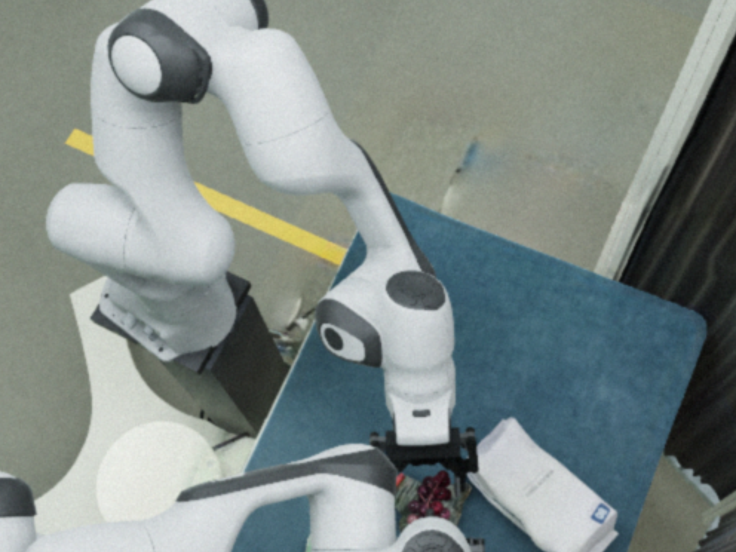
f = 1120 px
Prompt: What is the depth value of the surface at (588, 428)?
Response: 1.75 m

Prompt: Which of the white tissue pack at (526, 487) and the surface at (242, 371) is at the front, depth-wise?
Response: The white tissue pack at (526, 487)

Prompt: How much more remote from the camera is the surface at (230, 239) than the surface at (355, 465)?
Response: 0.27 m

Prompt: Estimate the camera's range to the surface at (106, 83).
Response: 1.35 m

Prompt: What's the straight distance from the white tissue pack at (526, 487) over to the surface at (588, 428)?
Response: 0.19 m

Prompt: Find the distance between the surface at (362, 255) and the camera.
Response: 1.87 m

